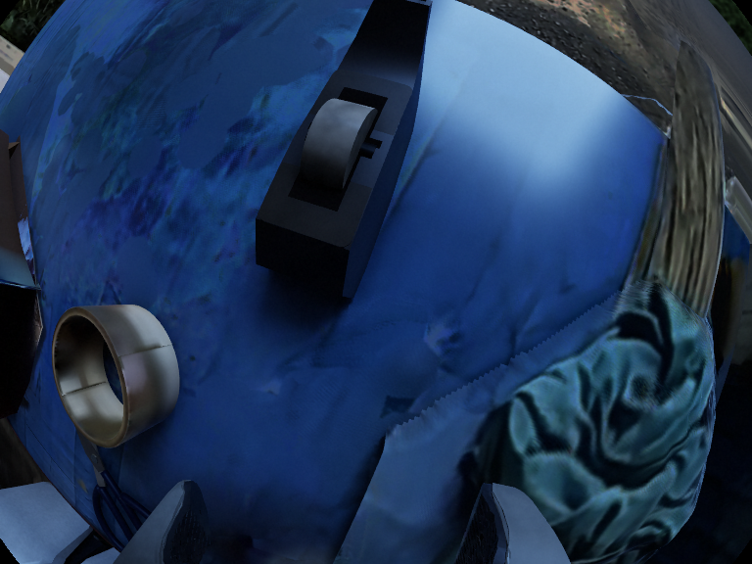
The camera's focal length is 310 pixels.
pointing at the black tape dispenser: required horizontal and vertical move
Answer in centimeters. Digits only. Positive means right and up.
[+0.4, +12.3]
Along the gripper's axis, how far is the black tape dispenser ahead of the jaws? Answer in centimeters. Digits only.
5.3
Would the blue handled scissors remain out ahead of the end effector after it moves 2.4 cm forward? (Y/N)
Y.
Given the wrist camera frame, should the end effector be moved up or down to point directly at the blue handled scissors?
down
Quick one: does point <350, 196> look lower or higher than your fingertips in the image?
Higher.
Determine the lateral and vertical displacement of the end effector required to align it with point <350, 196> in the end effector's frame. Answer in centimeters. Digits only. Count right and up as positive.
[+0.5, +9.5]
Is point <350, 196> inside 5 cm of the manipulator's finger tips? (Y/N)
N.
